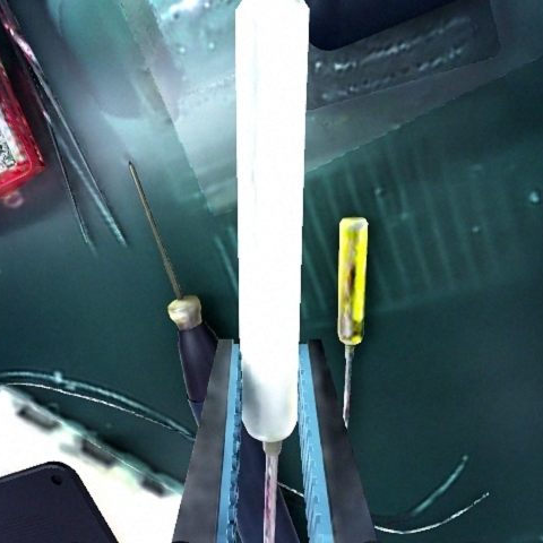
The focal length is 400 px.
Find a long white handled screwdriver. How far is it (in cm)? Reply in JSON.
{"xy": [275, 413], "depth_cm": 13.2}
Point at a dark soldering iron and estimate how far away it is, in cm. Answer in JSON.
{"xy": [195, 337], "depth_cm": 22.9}
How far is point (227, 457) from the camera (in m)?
0.102
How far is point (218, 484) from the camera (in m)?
0.095
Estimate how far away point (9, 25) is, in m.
0.220
